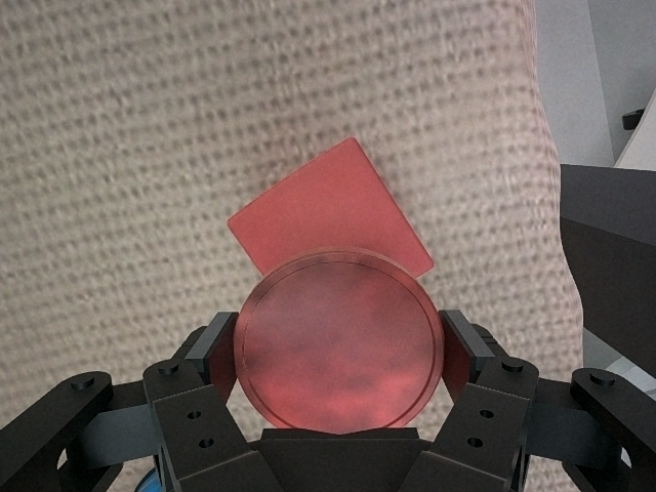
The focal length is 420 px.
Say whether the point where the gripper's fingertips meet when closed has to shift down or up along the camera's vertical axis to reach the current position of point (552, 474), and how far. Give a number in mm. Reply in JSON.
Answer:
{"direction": "down", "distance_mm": 133}

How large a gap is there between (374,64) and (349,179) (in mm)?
96

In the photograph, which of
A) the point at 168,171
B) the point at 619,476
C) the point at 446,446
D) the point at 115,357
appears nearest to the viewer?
the point at 446,446

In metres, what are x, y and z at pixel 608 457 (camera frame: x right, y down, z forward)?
(0.063, 0.048, 0.095)

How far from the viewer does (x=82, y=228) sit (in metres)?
0.270

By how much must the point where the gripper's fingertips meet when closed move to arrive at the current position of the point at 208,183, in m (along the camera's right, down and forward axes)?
(-0.078, -0.071, 0.111)

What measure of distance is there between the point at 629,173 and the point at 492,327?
0.387 metres

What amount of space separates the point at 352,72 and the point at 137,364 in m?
0.238

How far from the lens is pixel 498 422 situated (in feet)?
0.247

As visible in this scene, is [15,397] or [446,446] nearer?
[446,446]

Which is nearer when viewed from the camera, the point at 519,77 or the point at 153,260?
the point at 519,77

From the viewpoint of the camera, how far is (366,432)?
84 millimetres

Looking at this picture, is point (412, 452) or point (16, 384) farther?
point (16, 384)

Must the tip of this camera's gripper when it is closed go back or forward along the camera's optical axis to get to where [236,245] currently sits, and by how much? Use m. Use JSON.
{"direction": "forward", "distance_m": 0.120}

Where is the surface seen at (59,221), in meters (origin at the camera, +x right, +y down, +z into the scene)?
(-0.171, -0.015, 0.269)

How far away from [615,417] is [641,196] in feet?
1.474

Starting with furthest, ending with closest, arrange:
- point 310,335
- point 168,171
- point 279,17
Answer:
point 168,171
point 279,17
point 310,335

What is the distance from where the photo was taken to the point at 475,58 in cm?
24.3

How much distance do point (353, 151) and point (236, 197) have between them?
104 millimetres

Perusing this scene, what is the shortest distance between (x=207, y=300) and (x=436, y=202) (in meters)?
0.161

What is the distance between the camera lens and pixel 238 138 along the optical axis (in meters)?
0.256

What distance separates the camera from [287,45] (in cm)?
24.3

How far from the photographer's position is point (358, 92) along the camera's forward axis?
9.78 inches

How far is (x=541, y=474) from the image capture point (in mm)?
305

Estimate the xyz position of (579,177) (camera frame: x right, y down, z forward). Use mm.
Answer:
(348, -94, 585)

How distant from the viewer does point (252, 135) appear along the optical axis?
25.5cm

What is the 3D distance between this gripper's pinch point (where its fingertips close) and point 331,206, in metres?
0.065
